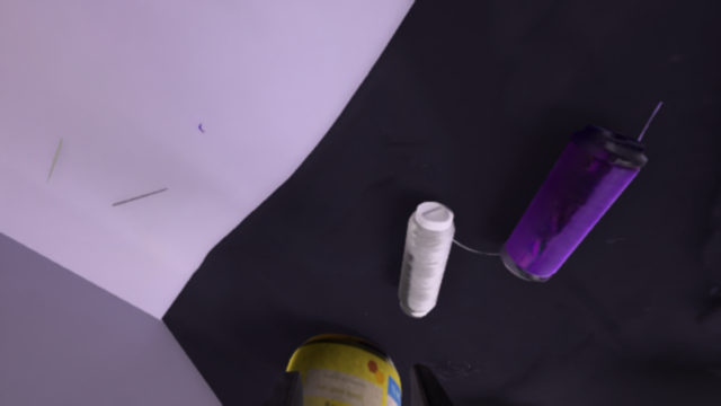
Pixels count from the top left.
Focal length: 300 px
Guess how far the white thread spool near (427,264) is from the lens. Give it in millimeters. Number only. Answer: 121
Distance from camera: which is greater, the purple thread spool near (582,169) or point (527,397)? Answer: point (527,397)
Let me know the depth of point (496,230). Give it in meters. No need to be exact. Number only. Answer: 0.13
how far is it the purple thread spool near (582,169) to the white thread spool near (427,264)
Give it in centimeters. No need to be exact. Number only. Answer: 6
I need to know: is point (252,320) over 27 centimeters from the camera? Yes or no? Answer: no
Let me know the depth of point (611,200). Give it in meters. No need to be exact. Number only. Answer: 0.09
